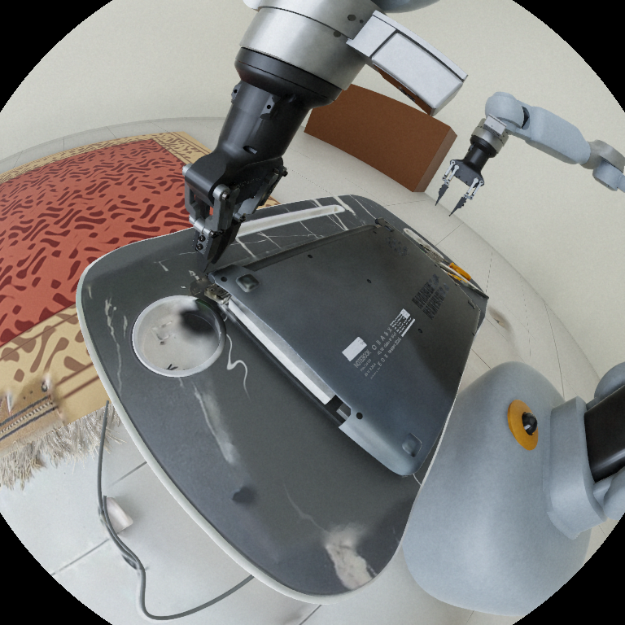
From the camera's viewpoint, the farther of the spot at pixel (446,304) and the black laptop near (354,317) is the spot at pixel (446,304).
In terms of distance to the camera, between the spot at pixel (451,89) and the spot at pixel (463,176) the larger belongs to the spot at pixel (463,176).
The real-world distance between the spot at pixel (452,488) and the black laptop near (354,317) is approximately 30 centimeters.
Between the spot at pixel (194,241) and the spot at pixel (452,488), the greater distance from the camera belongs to the spot at pixel (452,488).
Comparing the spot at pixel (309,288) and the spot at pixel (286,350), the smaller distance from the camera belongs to the spot at pixel (286,350).
